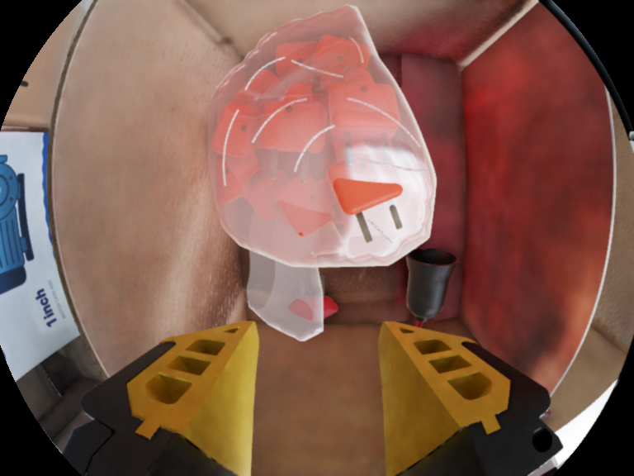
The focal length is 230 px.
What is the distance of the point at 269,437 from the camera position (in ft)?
0.315

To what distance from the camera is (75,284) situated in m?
0.047

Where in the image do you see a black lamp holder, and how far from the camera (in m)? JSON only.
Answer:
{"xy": [421, 285], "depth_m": 0.150}

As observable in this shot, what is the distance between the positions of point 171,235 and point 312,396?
0.429 feet

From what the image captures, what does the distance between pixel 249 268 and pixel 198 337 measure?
0.130m

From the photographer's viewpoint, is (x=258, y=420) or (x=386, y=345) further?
(x=258, y=420)

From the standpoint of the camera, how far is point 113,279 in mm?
65

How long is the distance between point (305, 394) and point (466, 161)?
0.214 m

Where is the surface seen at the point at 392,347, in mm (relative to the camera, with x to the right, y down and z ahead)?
(26, 38, 71)

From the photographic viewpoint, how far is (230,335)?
69 millimetres

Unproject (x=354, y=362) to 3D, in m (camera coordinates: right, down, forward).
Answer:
(0.028, 0.093, 0.155)

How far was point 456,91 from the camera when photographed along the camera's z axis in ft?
0.475

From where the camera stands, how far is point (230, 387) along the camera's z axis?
0.166 feet

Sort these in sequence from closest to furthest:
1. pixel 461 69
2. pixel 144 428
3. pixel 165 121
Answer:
pixel 144 428 < pixel 165 121 < pixel 461 69

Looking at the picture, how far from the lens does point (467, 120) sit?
0.144 metres

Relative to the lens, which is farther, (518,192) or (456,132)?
(456,132)

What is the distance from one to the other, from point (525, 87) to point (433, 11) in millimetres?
74

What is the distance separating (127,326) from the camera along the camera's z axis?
6.8cm
